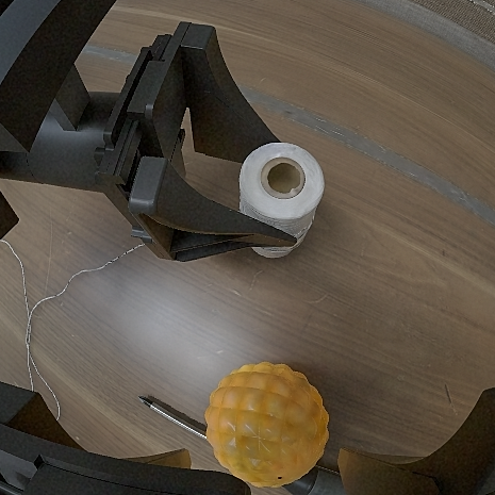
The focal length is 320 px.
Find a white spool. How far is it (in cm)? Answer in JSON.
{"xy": [283, 181], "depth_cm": 20.4}
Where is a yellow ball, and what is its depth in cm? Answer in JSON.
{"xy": [282, 430], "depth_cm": 16.6}
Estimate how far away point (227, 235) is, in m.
0.180
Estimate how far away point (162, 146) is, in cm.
13.7
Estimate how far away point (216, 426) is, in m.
0.177
